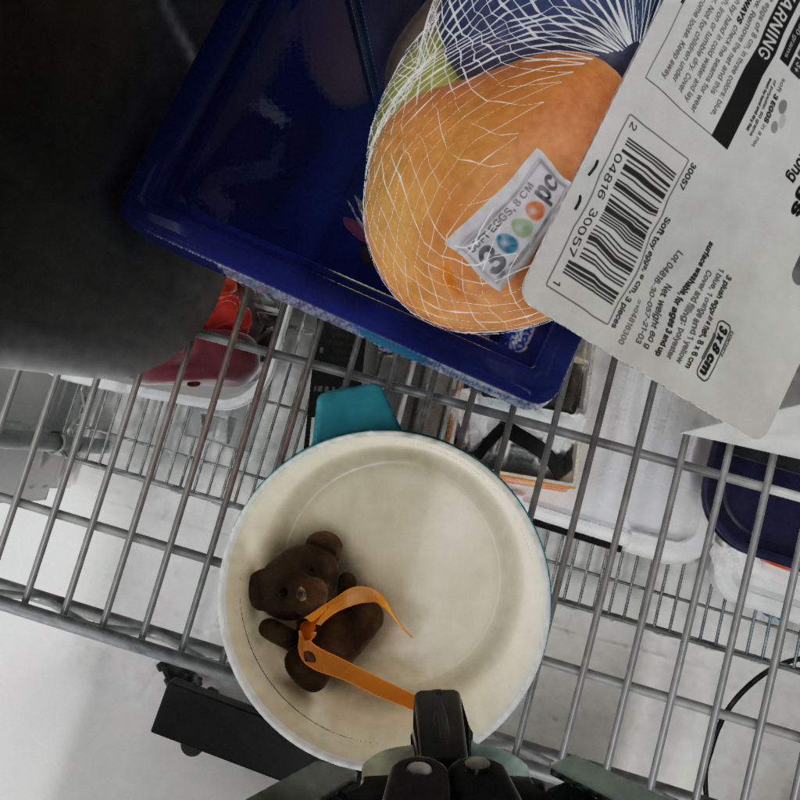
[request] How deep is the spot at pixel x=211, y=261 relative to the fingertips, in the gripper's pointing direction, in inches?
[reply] 0.4 inches
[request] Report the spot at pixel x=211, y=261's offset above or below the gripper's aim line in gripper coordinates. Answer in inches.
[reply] 5.0 inches up
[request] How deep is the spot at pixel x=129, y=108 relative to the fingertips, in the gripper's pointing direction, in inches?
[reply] 0.3 inches
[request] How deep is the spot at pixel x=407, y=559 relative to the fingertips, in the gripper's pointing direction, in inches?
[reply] 5.0 inches
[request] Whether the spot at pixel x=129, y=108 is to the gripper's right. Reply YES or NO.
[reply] NO
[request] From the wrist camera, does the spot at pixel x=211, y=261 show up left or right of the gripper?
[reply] Left
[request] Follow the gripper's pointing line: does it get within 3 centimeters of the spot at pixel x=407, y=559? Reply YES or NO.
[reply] YES
